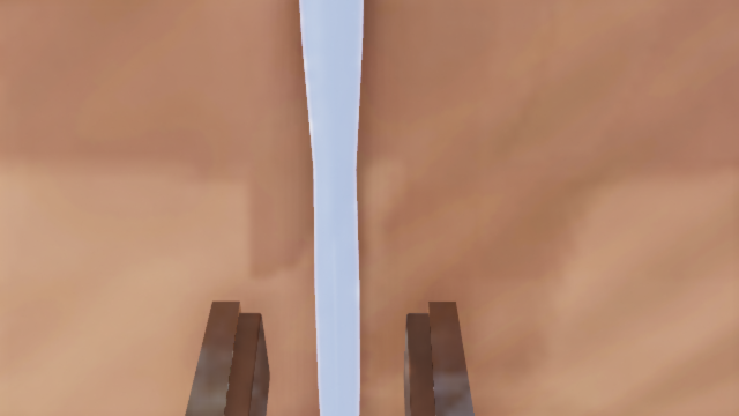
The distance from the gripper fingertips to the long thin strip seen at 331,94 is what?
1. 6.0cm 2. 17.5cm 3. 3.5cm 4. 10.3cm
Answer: 3.
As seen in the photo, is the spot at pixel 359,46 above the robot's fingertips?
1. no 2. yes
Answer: 2.
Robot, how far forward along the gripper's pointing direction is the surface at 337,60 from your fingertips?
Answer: 1.8cm
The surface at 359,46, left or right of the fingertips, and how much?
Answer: 0.4cm to the right
